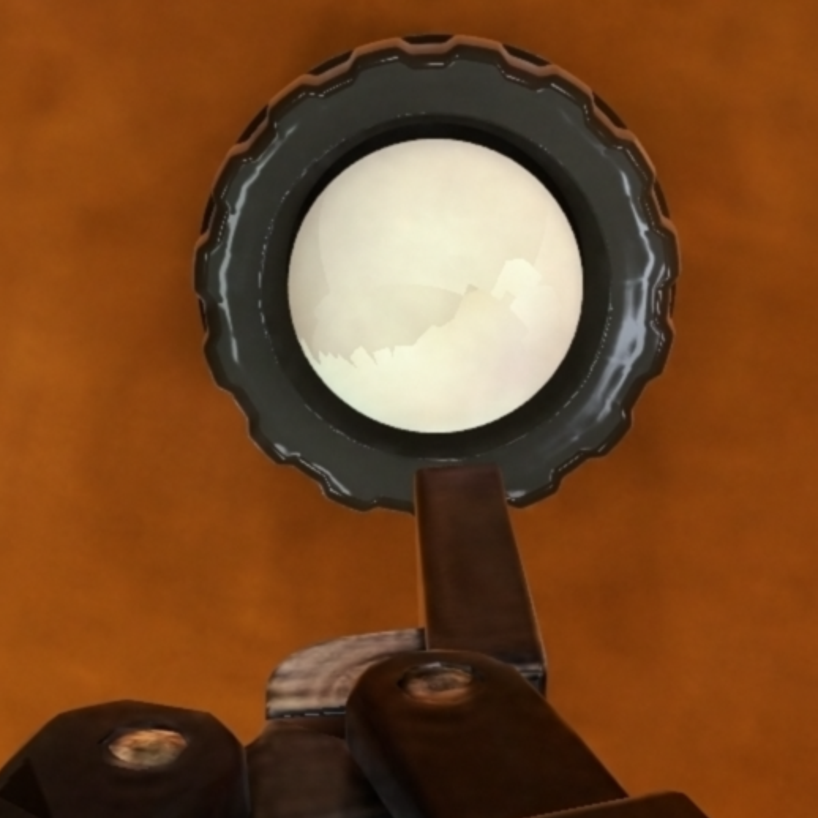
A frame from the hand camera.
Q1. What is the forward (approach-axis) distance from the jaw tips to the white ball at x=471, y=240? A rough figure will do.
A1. 2 inches

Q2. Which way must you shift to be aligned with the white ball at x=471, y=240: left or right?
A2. left

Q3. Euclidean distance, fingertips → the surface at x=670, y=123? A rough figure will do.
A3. 5 inches

